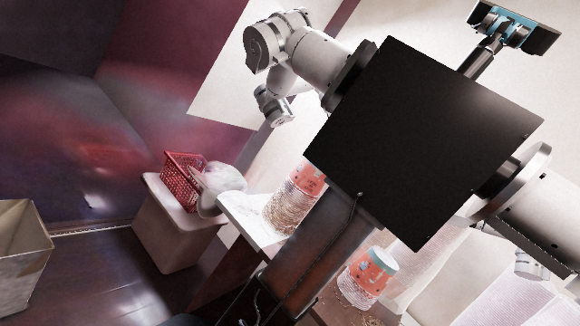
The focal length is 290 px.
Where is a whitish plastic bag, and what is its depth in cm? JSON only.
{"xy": [217, 180], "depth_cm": 131.2}
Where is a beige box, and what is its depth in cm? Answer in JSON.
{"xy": [155, 222], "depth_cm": 149.9}
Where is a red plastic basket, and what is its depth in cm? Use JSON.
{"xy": [185, 195], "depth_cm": 140.0}
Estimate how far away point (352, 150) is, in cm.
55.3
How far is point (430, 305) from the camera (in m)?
1.318
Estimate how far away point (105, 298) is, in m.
1.210
